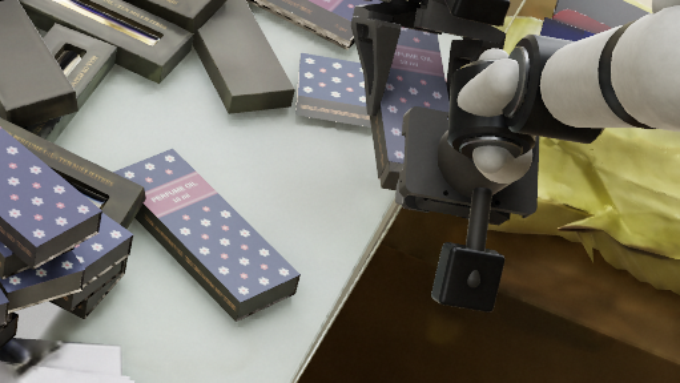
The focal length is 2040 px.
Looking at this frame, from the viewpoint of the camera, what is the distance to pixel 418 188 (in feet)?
4.704

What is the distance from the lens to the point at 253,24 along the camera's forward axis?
1.788m

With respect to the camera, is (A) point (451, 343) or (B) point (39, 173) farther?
(A) point (451, 343)

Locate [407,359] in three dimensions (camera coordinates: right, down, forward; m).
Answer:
(0.070, 0.173, 2.100)

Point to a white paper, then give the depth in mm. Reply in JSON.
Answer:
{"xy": [77, 354], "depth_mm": 1489}

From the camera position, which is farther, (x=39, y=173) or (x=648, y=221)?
(x=648, y=221)

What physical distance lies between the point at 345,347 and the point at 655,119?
105.1cm

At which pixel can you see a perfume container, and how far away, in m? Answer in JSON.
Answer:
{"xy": [77, 4], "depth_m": 1.760}

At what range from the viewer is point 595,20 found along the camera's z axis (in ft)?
6.635

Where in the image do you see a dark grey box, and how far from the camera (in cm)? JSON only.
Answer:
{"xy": [237, 47], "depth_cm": 176.0}

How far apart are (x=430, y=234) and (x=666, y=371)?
0.883 ft

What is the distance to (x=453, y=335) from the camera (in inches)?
81.05

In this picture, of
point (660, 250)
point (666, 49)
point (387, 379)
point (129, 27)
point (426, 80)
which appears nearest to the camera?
point (666, 49)

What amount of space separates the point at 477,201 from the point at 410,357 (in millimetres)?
694

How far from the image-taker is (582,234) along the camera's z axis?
1.962 m

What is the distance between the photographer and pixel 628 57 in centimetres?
110.3

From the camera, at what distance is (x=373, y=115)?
1.589 m

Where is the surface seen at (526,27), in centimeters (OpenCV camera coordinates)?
(18.5, -16.3, 202.4)

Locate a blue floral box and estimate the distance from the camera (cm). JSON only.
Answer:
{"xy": [249, 286], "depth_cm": 154.4}

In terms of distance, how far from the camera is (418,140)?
4.738ft

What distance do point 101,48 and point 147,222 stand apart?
0.200m
